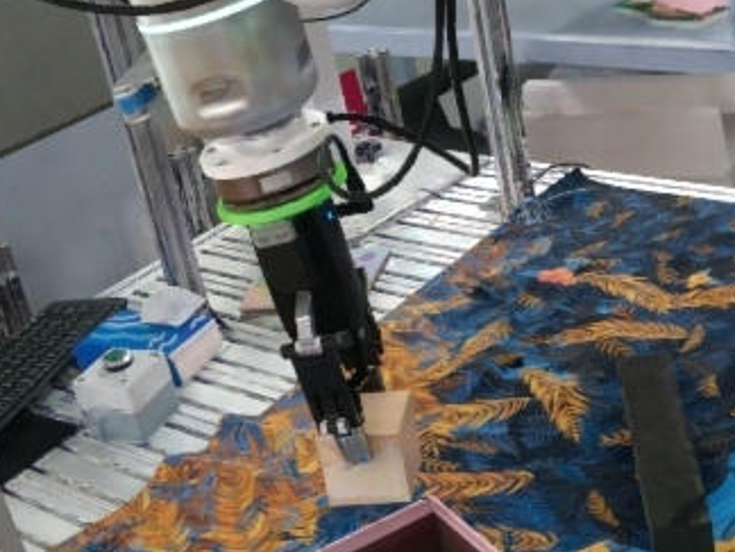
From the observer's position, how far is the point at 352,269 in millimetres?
1006

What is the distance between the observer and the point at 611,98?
2274mm

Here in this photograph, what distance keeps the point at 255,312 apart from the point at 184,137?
576mm

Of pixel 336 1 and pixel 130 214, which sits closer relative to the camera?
pixel 336 1

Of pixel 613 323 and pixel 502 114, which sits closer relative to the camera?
pixel 613 323

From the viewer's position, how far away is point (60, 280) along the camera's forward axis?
205.2 cm

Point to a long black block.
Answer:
(665, 419)

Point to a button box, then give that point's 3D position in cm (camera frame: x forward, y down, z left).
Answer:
[141,380], at (148.3, 10.6, 22.9)

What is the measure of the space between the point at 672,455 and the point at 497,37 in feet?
2.157

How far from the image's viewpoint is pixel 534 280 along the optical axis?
5.382 ft

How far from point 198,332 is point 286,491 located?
31.6 cm

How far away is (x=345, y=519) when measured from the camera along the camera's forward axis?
1.282 metres

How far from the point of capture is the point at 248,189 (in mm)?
938

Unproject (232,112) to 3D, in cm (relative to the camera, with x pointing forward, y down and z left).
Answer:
(90.5, -10.2, 8.4)

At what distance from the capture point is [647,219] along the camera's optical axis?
1.734 meters

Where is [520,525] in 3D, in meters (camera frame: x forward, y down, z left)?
(1.235, 0.213, -0.131)

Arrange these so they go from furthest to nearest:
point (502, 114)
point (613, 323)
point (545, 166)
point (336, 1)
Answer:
point (545, 166)
point (502, 114)
point (613, 323)
point (336, 1)

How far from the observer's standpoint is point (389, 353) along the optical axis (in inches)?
61.37

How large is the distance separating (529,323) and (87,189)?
781mm
